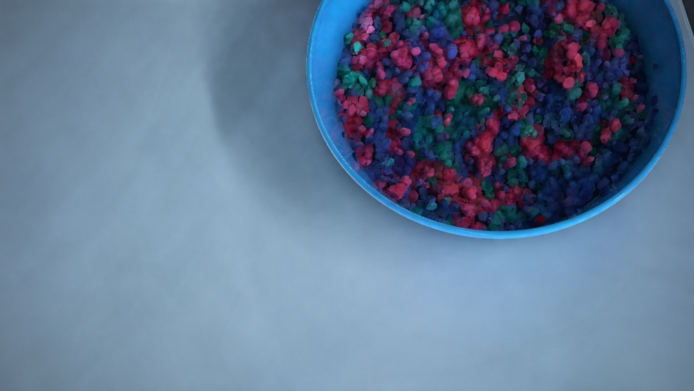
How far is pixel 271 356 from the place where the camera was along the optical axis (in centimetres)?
102.4

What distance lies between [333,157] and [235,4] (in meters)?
0.100

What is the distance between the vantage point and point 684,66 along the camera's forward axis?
1.006 meters

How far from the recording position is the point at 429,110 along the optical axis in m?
1.031

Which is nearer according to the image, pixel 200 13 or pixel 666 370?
pixel 666 370

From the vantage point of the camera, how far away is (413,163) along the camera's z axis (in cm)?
102.7

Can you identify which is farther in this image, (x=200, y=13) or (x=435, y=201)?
(x=200, y=13)

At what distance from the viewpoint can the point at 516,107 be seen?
3.400ft

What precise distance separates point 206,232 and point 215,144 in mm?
47

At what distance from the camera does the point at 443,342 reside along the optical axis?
1024 millimetres

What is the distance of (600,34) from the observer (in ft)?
3.425

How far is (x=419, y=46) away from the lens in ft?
3.425

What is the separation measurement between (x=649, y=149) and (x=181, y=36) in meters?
0.247

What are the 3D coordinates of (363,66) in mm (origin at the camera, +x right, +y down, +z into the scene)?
(8, -62, 1046)

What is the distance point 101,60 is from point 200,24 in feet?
0.175

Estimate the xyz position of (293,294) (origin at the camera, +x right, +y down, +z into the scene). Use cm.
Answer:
(-2.6, 4.7, 103.6)

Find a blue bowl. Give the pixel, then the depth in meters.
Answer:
(668, 50), 1.023 meters
